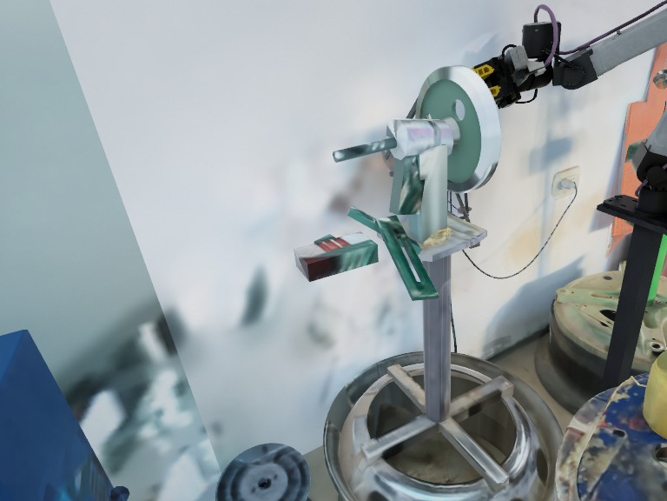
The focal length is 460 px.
Query: Of the point at (413, 483) and the wheel rim machine stand near (398, 420), which is a longer way from the camera?
A: the wheel rim machine stand near (398, 420)
B: the point at (413, 483)
Result: A
Query: does the camera sit more than 0.4 m from the point at (437, 110)
A: No
B: Yes
Result: B
Query: Estimate the distance from the camera to the point at (504, 382).
A: 1.30 m
B: 0.65 m
Result: A
Query: In this picture, how far from the camera is the point at (528, 400)?
A: 1.34 m
B: 2.73 m
Result: A
Query: Is the camera more than 1.7 m away from the point at (366, 403)?
A: No
B: Yes
Result: A
Query: Could you estimate how far the point at (294, 477) is from the camera?
A: 0.59 m
B: 1.26 m
C: 2.69 m
Result: B
Query: how far away is the point at (437, 110) from the wheel rim machine stand near (398, 420)
A: 1.11 m
B: 2.16 m
C: 0.29 m
D: 0.57 m
Result: A
